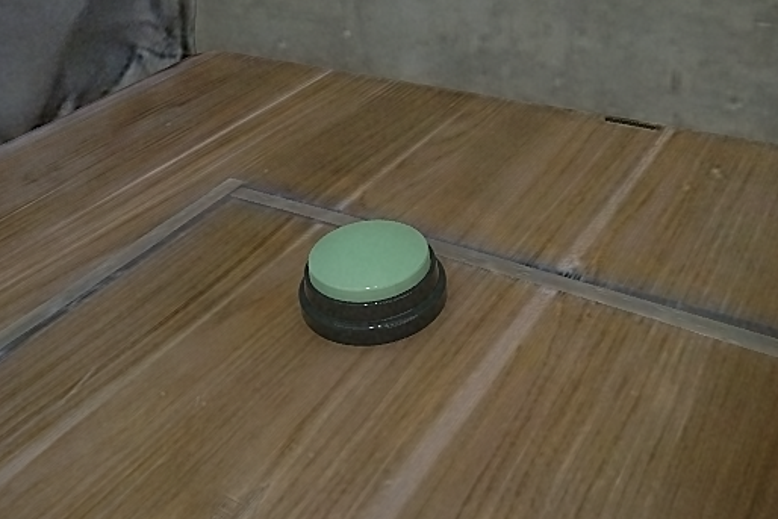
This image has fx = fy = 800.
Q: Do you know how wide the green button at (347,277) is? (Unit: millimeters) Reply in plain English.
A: Roughly 86 mm.
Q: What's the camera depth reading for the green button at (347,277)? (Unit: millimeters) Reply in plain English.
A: Approximately 438 mm.
